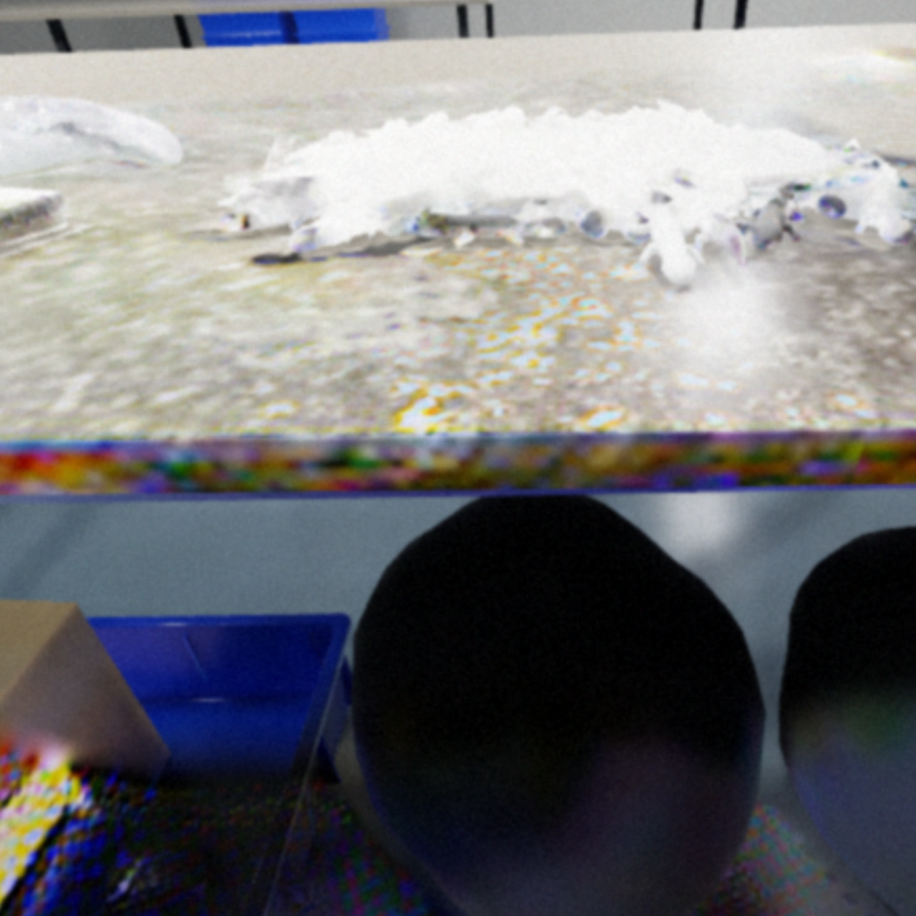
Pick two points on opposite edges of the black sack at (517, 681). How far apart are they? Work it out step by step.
Actual size ≈ 41.1 cm
Edge pixels: (394, 558), (718, 882)
Size in the image = √((718 − 394)² + (882 − 558)²) = 458 px
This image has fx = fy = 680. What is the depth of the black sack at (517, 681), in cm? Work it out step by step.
Depth = focal length × actual size ÷ size in the image = 680 × 41.1 ÷ 458 = 61.0 cm
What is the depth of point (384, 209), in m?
0.319
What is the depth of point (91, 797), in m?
0.744
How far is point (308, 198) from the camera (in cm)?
36.2
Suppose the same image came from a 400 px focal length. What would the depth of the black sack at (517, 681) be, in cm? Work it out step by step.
Depth = focal length × actual size ÷ size in the image = 400 × 41.1 ÷ 458 = 35.9 cm
